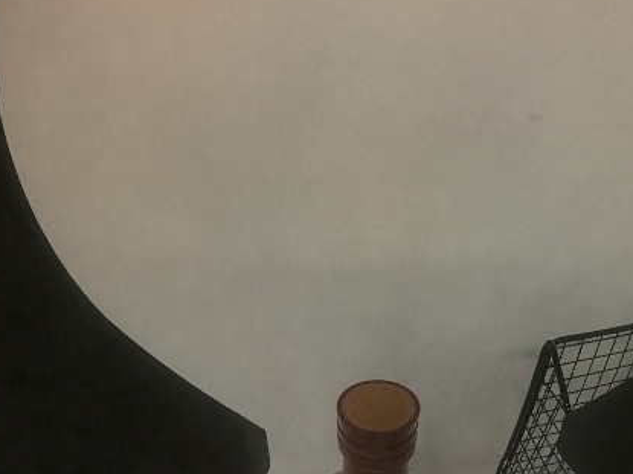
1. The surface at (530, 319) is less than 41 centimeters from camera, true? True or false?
True
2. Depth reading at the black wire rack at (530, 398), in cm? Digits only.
16.8
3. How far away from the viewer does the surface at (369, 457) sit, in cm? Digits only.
11.8
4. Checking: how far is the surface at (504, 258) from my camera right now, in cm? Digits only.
20.1
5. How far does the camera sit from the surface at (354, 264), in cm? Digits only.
20.9
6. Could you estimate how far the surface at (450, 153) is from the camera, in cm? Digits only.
18.5
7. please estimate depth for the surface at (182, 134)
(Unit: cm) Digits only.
19.5
